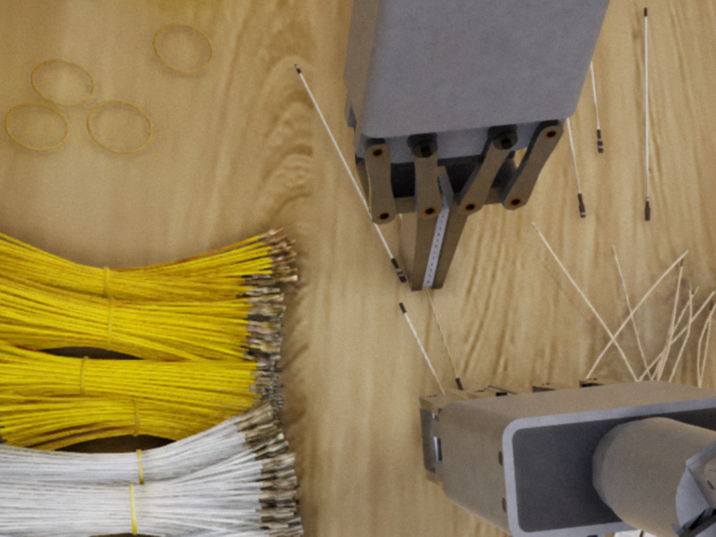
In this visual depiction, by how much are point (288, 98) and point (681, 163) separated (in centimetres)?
18.5

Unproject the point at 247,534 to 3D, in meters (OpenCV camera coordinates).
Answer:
(-0.044, 0.105, 1.186)

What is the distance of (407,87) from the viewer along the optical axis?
3.934ft

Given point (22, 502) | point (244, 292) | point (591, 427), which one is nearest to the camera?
point (591, 427)

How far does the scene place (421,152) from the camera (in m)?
1.237

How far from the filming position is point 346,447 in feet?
4.165

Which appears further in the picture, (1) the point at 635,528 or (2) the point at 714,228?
(2) the point at 714,228

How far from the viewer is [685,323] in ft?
4.381

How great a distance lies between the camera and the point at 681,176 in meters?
1.390

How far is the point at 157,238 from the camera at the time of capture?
1.328 m

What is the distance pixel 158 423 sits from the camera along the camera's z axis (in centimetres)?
124.4

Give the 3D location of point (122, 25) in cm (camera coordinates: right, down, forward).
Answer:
(-11.0, -11.4, 140.5)

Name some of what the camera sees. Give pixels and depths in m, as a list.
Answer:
- white wire (647, 216): 1.369 m

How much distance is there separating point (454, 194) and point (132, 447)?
173 mm

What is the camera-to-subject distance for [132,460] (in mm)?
1208

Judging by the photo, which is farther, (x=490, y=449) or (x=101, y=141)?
(x=101, y=141)

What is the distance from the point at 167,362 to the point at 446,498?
130 millimetres

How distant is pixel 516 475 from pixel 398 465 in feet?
0.696
